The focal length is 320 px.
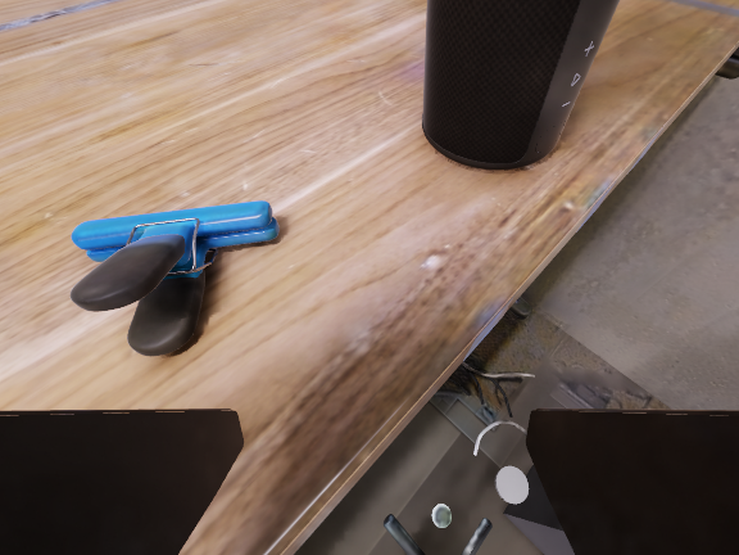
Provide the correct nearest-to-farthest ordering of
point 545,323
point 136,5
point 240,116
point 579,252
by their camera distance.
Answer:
point 240,116
point 136,5
point 579,252
point 545,323

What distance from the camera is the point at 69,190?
0.610 feet

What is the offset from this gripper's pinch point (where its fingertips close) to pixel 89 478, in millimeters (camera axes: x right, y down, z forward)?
(-43, -10, -33)

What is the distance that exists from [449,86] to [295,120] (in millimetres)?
105

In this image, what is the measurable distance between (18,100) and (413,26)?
11.47 inches

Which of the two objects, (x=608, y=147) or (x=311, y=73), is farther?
(x=311, y=73)

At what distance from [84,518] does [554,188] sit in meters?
0.189

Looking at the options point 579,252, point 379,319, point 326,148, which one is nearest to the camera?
point 379,319

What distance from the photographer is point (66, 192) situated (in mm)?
186

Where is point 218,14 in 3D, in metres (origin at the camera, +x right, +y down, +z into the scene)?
(-0.134, -0.241, 0.313)

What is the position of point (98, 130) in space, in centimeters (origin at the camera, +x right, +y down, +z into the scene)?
(-16.2, -9.0, 21.7)

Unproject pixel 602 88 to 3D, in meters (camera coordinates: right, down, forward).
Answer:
(0.162, -0.130, 0.201)

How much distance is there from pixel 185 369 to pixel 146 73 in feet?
0.798

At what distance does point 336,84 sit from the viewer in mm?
228

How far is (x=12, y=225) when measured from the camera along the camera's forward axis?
0.175 m

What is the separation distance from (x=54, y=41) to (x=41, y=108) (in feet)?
0.372

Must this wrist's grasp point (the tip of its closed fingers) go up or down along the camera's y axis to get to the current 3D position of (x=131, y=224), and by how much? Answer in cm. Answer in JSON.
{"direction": "up", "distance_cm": 6.0}

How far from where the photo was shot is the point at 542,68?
120mm

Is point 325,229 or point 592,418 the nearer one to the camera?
point 592,418

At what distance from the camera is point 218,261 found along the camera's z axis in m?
0.149

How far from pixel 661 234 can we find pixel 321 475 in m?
0.805

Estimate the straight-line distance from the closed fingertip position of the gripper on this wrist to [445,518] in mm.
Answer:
586

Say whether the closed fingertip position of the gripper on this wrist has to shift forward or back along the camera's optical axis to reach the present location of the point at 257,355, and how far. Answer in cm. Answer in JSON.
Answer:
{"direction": "forward", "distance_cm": 4.0}

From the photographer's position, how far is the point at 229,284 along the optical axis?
14.2cm

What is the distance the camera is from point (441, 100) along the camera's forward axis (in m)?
0.151

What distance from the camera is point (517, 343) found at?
976 mm

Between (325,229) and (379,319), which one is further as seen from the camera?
(325,229)
